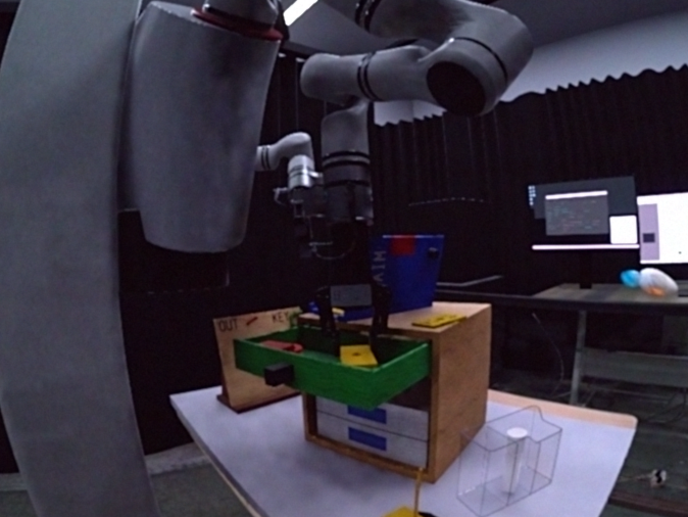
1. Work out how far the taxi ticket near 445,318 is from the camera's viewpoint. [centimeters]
47.7 cm
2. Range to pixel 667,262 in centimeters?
107.3 cm
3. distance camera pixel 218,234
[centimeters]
37.0 cm
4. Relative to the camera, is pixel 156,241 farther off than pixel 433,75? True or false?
true
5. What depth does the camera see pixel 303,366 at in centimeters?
38.3 cm
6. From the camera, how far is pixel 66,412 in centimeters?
28.4 cm
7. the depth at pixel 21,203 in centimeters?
26.2 cm
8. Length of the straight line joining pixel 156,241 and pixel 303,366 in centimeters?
20.2 cm
